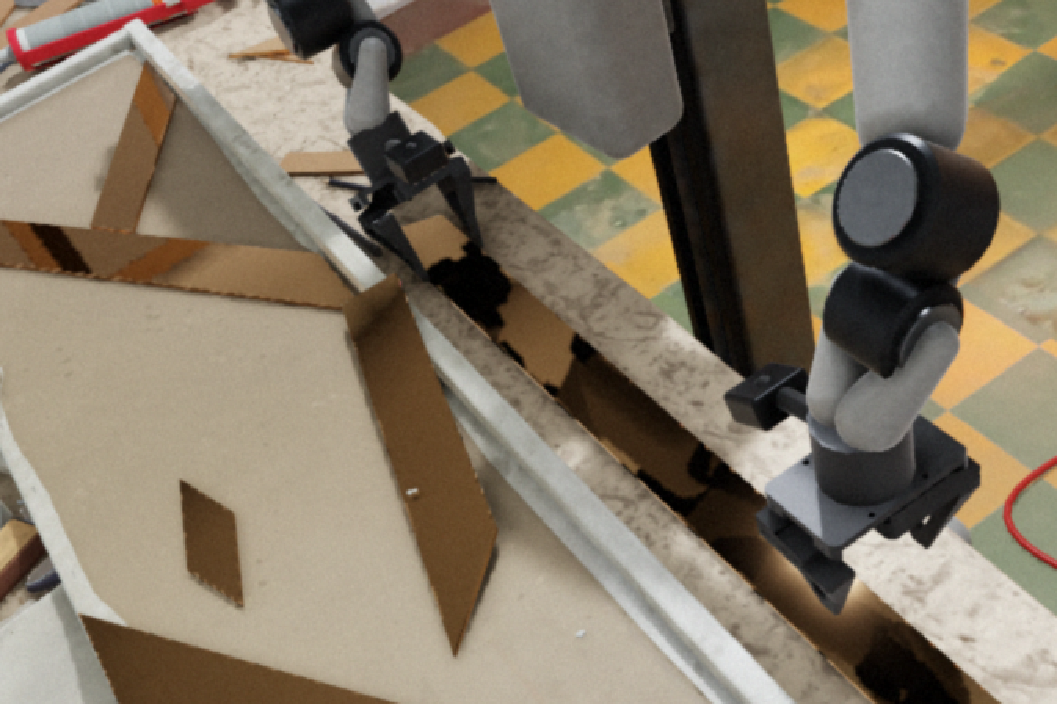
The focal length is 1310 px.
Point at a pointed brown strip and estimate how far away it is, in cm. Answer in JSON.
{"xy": [457, 552], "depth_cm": 93.2}
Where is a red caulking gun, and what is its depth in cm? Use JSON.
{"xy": [156, 0], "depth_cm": 169.9}
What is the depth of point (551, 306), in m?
1.197
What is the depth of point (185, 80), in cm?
143.8
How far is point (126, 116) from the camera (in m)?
1.462
